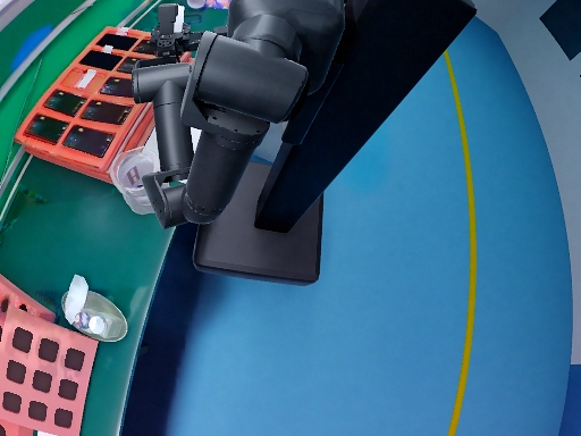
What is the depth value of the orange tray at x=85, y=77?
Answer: 73.4 centimetres.
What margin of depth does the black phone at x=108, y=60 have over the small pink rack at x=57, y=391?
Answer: 29.4 centimetres.
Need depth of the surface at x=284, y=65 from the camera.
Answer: 31.4 centimetres.
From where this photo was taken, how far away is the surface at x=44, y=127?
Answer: 63.7 centimetres.
